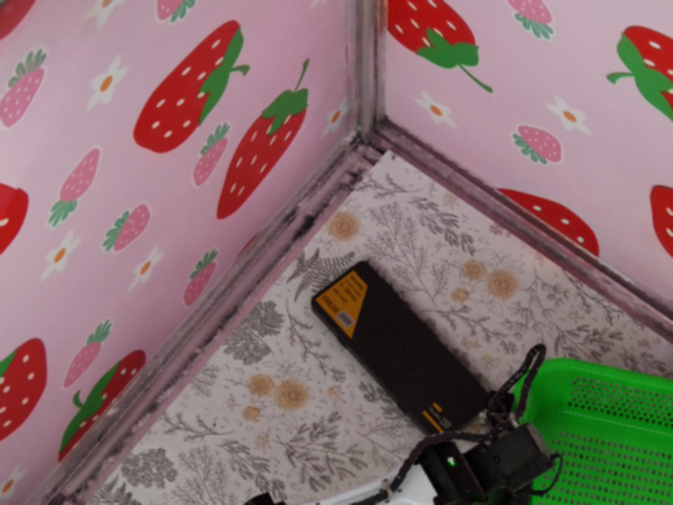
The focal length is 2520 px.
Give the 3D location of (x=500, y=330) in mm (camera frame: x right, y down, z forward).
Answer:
(205, 98, 3160)

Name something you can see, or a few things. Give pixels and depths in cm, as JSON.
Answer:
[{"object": "green plastic basket", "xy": [553, 418], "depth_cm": 310.5}, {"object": "black box", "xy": [436, 404], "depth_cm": 309.5}]

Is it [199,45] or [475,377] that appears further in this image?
[475,377]

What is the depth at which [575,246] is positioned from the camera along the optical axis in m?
3.242

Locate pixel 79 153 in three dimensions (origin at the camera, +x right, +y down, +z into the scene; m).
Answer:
(-0.267, -0.103, 2.616)

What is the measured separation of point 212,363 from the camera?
3.147m

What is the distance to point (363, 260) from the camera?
10.509 ft

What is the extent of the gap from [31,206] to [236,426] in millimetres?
610

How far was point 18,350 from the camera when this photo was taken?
2.794m

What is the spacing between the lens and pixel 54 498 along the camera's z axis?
3.128m

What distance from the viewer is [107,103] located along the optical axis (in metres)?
2.603

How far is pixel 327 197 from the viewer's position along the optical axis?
129.60 inches

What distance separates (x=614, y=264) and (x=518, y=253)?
12.3 centimetres

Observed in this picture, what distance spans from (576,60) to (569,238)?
433 millimetres

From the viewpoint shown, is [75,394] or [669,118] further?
[75,394]

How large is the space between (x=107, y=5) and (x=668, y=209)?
832 millimetres

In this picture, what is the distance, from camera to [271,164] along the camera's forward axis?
314.7 cm

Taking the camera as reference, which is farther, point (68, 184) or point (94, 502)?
point (94, 502)
